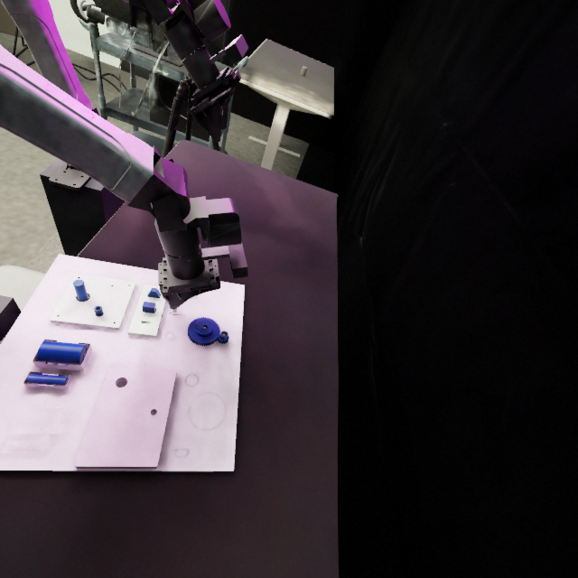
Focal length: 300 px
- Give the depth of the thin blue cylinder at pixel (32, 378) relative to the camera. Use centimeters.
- From the lens, the thin blue cylinder at pixel (32, 378) is about 45.1 cm away.
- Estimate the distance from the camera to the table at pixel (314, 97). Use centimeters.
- The camera's distance to the table at pixel (314, 97) comes out to 183.7 cm.
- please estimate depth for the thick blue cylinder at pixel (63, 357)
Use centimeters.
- The estimated depth of the thick blue cylinder at pixel (63, 357) from the camera is 47.1 cm.
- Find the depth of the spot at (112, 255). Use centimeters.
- The spot at (112, 255) has a depth from the camera of 66.1 cm.
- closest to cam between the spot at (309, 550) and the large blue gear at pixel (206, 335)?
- Of the spot at (309, 550) and the large blue gear at pixel (206, 335), the shallower in depth is the spot at (309, 550).
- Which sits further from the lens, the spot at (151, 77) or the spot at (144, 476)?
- Between the spot at (144, 476) and the spot at (151, 77), the one lying at greater depth is the spot at (151, 77).
